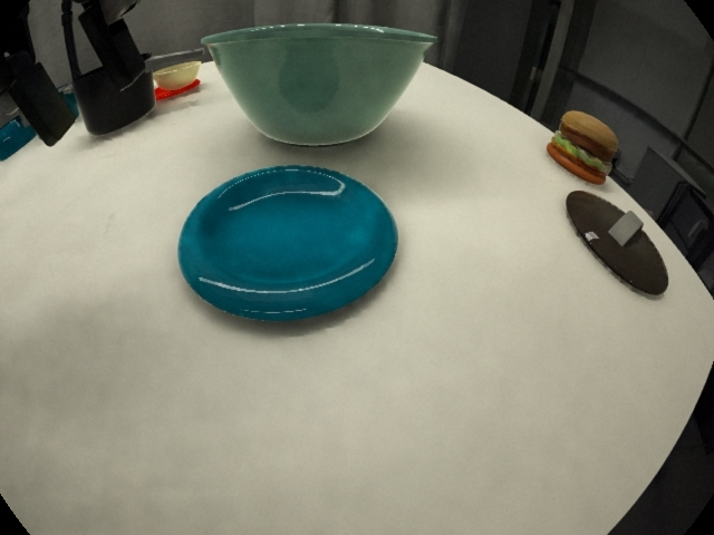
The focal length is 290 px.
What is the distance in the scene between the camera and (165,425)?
7.4 centimetres

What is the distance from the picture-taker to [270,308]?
0.10m

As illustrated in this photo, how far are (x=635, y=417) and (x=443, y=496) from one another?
104mm

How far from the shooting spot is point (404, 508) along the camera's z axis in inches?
2.57

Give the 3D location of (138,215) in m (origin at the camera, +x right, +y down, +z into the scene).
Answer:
(-0.134, -0.032, 0.142)

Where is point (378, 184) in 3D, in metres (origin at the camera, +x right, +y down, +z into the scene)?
(0.013, -0.050, 0.171)

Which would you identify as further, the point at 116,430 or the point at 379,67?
the point at 379,67

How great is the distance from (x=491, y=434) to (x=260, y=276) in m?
0.10

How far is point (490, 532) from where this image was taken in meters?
0.06

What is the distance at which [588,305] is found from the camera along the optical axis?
0.12 metres

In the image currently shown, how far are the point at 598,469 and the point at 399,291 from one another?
11.7 cm

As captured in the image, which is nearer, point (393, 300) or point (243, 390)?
point (243, 390)

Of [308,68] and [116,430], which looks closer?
[116,430]

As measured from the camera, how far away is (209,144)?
0.666 ft

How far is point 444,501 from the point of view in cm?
6.7

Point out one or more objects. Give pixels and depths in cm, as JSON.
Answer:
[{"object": "dark round lid", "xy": [632, 246], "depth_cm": 14.3}, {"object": "pale yellow bowl", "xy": [179, 73], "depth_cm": 29.4}, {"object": "teal plate", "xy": [288, 262], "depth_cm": 12.2}, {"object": "black pot", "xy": [115, 107], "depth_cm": 21.8}, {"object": "green bowl", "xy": [307, 86], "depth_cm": 13.5}, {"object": "toy hamburger", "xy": [581, 135], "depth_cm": 20.3}]

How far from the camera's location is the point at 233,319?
10.5 centimetres

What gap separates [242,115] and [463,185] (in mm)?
219
